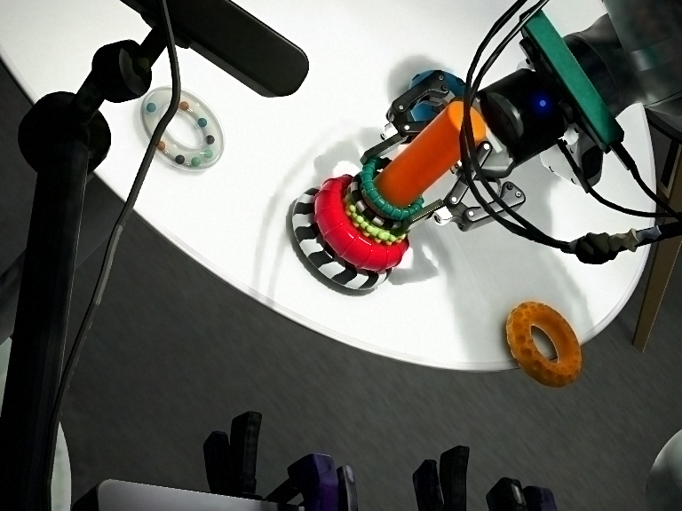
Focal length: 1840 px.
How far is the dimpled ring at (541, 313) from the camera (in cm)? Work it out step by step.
True size ≈ 8.8 cm
Edges: (519, 304), (568, 384)
Apparent size = sqrt((568 - 519)^2 + (384 - 304)^2) = 94 px
Distance = focal length * true size / apparent size = 1840 * 8.8 / 94 = 172.3 cm
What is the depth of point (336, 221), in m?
1.575
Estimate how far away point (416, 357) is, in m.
1.627
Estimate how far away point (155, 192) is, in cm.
153.2
